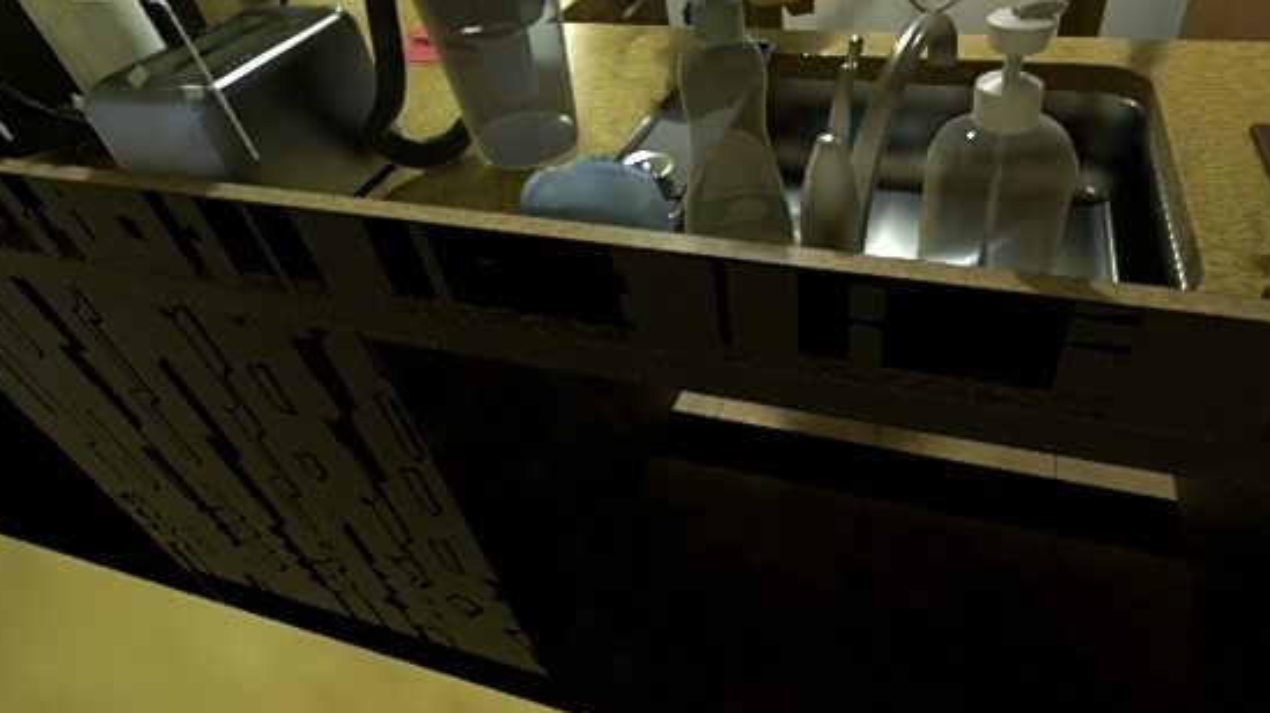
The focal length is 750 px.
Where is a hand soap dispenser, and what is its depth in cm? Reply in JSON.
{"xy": [1016, 163], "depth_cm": 44.7}
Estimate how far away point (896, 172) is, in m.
1.01
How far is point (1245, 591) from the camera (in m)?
0.95
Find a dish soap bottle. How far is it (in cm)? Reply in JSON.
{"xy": [727, 197], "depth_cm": 51.1}
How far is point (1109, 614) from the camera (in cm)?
124.3
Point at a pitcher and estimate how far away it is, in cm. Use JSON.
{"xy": [484, 17], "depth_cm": 68.4}
